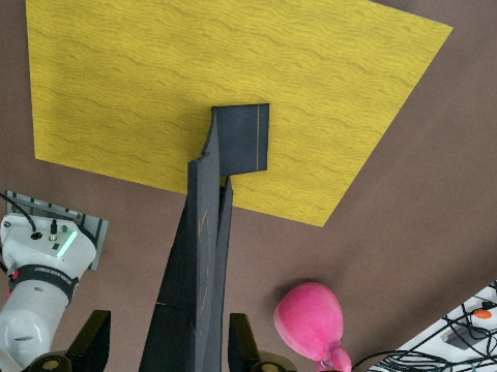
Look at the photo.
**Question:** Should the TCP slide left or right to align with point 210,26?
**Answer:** right

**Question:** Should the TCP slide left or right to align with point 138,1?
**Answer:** left

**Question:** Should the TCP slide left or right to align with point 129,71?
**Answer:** left

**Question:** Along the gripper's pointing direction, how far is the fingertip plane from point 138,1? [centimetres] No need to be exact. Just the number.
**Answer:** 30

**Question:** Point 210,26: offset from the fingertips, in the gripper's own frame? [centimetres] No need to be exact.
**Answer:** right 3, up 25 and forward 31

